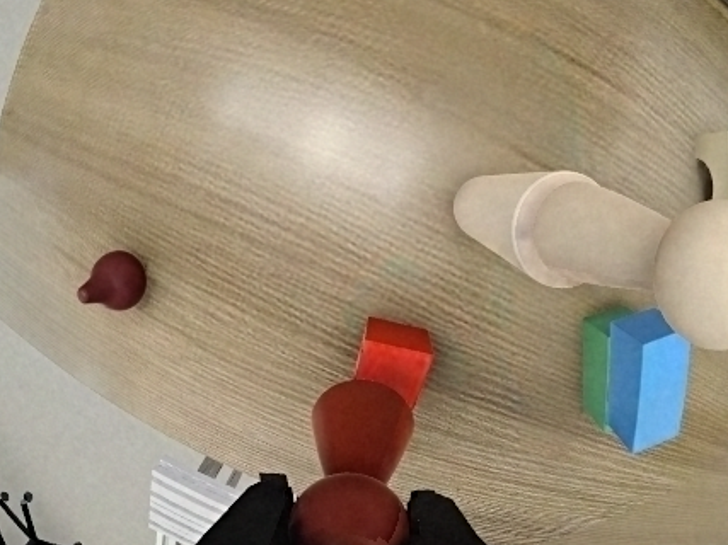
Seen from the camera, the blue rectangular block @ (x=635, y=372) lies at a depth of 132 millimetres.
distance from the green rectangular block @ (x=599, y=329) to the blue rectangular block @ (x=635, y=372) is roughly 35 millimetres
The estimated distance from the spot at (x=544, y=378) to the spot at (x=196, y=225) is 198 millimetres.
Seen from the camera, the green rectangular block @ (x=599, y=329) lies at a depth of 164 millimetres.
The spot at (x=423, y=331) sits 185 millimetres from the camera.
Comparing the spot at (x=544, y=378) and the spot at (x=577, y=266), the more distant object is the spot at (x=544, y=378).
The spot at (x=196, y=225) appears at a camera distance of 185 millimetres.
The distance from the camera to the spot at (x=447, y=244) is 179 millimetres.
